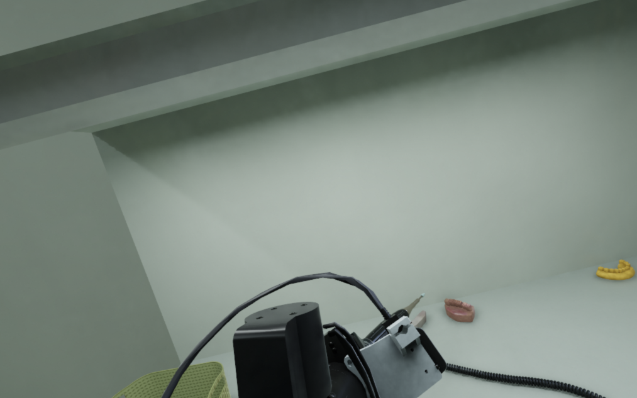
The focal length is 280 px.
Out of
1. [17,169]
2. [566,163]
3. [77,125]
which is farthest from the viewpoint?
[17,169]

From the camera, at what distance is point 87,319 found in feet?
3.885

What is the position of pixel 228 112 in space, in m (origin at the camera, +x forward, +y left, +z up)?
(0.515, 0.165, 0.158)

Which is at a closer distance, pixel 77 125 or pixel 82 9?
pixel 77 125

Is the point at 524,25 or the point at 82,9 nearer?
the point at 524,25

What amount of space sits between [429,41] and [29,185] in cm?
144.8

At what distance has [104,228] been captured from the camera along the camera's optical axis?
1.089 meters

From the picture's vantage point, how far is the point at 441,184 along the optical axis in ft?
1.788

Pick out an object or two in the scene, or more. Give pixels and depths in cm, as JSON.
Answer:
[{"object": "black coiled cord", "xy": [491, 377], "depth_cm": 39.6}, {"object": "pink dental model", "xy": [461, 314], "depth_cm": 51.4}, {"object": "yellow dental model", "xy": [628, 273], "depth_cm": 52.0}]

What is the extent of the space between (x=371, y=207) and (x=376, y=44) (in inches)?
12.53

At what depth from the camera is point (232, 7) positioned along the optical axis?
232 millimetres

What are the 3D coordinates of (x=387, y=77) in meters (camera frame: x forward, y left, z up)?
(0.508, -0.124, 0.221)

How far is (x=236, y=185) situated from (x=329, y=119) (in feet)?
0.708

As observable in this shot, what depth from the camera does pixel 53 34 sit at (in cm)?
95.6

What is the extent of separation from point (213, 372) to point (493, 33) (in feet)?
2.441

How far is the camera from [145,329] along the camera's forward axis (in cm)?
116.8

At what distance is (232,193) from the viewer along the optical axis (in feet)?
1.777

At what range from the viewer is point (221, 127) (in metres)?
0.519
